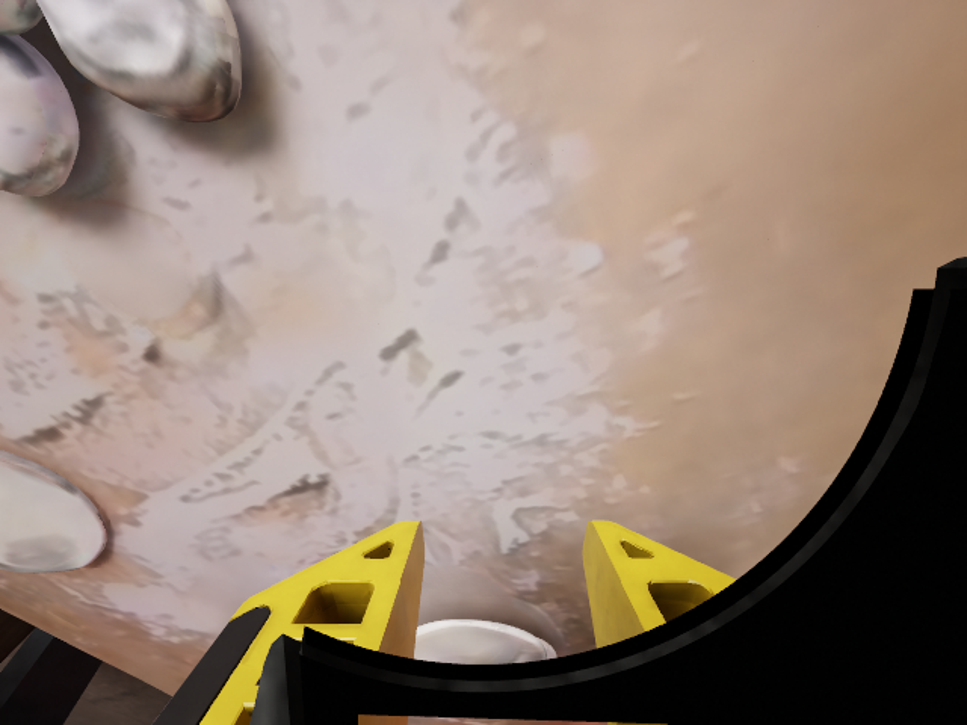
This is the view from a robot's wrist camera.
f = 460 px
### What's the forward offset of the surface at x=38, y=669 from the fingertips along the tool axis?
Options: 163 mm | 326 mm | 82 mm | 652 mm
82 mm

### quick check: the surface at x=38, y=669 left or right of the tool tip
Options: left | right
left

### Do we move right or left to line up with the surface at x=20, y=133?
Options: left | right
left

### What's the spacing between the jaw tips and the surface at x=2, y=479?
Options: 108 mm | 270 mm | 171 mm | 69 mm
171 mm

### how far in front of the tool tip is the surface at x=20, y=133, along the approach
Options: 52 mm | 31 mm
31 mm

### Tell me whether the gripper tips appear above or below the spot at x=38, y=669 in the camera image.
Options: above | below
above

